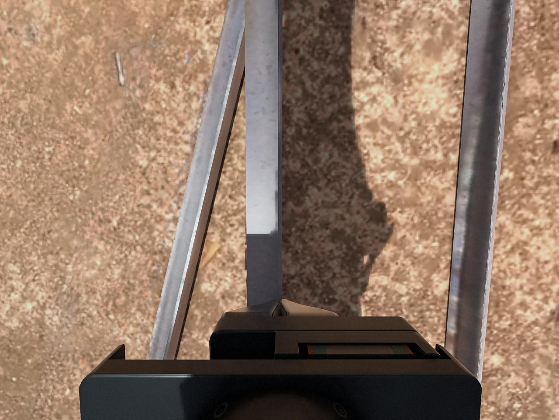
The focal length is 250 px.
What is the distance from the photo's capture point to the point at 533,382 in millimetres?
222

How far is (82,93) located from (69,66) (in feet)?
0.078

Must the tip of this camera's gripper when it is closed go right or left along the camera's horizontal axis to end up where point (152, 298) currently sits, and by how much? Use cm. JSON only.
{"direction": "left", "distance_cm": 11.4}

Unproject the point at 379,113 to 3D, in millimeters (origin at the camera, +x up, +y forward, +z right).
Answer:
(79, 205, 82)

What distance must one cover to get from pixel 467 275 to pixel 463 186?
0.240 ft

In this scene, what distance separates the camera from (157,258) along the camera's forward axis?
220mm

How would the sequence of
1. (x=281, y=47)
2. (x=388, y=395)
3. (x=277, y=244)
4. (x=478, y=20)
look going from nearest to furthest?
(x=388, y=395)
(x=281, y=47)
(x=277, y=244)
(x=478, y=20)

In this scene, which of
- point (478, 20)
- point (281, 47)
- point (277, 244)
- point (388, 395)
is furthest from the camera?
point (478, 20)

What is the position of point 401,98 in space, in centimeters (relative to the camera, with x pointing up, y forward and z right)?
(9.1, 20.3, 9.9)

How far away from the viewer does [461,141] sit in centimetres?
20.2

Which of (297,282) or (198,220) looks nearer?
(198,220)

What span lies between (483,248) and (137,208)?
28.6 centimetres

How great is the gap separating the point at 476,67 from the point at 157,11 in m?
0.256

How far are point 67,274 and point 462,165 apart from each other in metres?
0.352

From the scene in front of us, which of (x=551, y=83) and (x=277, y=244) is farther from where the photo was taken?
(x=551, y=83)

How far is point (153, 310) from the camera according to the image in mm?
224

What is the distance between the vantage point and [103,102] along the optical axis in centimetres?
20.9

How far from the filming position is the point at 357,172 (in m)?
0.209

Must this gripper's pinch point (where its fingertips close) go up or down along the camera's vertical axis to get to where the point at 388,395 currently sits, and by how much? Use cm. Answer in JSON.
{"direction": "up", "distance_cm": 1.9}

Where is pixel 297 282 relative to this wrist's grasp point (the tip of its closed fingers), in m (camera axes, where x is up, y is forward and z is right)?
(0.001, 0.055, 0.016)

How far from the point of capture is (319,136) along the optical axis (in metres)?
0.207

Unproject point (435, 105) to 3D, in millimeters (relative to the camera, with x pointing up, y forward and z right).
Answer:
(85, 203, 127)

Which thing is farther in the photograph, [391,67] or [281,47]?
[391,67]

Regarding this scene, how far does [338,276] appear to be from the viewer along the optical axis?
218mm

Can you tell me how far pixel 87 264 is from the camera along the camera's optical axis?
222mm

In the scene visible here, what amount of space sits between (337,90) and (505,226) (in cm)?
18.2

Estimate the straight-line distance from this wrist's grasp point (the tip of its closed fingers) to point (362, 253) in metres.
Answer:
0.092
